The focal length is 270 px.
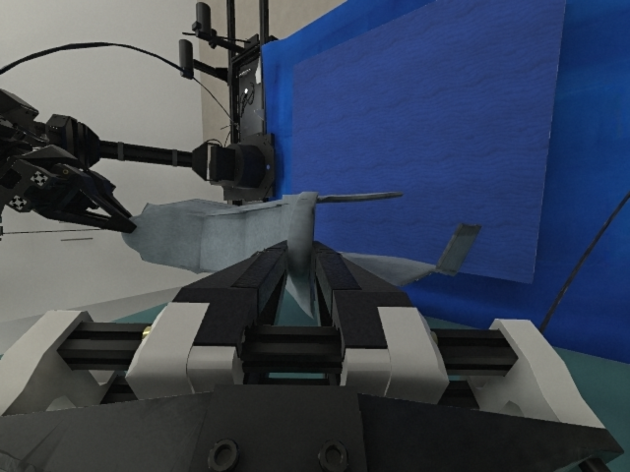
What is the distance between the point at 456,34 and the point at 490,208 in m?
0.275

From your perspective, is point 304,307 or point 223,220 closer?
point 304,307

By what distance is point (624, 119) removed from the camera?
1.188 ft

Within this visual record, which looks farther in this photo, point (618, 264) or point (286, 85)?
point (286, 85)

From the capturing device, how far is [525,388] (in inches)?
3.00

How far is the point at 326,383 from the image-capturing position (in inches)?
3.96

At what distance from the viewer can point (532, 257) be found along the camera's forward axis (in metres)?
0.380

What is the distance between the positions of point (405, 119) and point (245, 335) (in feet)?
1.640

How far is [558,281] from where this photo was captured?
1.368 ft

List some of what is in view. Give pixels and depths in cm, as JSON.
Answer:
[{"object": "shirt", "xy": [201, 230], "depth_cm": 35.1}]

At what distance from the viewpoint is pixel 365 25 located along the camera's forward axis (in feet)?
1.965

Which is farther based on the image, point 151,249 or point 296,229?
point 151,249

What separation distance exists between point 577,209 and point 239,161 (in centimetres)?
71.9

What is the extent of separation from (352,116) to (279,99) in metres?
0.330

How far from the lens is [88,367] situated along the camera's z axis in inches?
3.15

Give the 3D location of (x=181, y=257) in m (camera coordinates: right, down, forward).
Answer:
(-0.175, 0.028, 0.359)

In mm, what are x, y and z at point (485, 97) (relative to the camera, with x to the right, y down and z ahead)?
(252, -204, 403)

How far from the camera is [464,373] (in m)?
0.083
